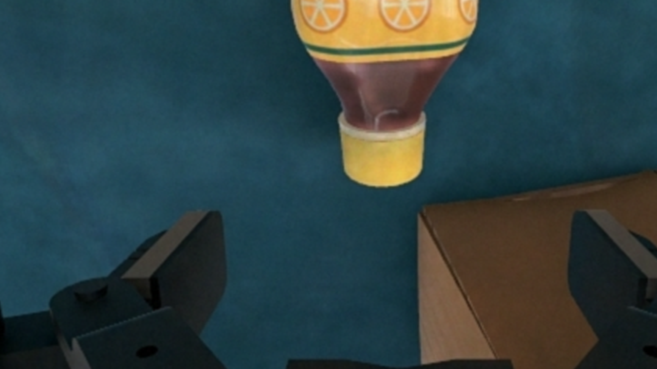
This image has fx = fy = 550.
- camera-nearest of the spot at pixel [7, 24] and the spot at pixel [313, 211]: spot at pixel [7, 24]
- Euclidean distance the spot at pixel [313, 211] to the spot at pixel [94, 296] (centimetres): 15.9
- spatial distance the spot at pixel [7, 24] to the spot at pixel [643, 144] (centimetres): 27.0
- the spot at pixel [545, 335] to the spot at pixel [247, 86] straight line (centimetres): 14.1
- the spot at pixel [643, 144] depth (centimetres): 25.4
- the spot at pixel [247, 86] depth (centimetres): 22.1
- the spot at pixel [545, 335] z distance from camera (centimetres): 17.0
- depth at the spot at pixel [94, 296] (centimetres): 9.5
